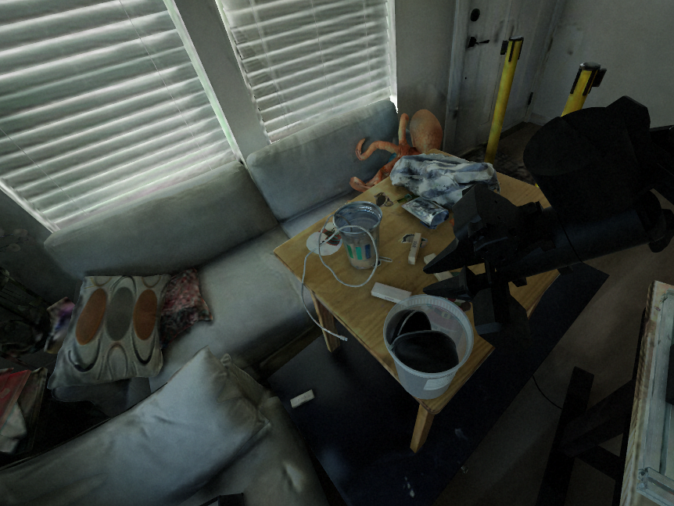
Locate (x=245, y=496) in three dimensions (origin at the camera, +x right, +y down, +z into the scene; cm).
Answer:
(-26.6, 71.7, 90.5)

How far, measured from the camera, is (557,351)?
1337 millimetres

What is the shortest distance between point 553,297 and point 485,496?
0.77 m

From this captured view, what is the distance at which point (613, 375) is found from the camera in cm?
122.9

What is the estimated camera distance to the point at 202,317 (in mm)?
1266

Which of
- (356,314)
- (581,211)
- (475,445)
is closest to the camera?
(581,211)

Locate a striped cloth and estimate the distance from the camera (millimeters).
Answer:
(423, 170), 773 millimeters

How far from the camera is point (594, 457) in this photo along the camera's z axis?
96.9 centimetres

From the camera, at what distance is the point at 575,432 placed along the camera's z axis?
0.94 meters

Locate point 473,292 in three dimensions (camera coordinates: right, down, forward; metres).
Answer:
(0.134, 0.038, 0.286)

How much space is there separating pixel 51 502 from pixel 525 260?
1331mm

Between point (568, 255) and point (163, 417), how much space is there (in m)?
1.09

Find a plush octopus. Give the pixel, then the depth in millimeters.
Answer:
(427, 127), 1514 millimeters

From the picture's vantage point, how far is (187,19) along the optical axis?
3.932 ft

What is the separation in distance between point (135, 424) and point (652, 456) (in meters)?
1.26

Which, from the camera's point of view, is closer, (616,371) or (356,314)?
(356,314)

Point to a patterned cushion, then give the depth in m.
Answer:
[114,328], 1.148 m

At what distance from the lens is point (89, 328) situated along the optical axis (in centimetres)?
113.8

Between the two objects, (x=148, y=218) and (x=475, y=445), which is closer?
(x=475, y=445)

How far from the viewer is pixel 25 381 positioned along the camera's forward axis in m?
1.10
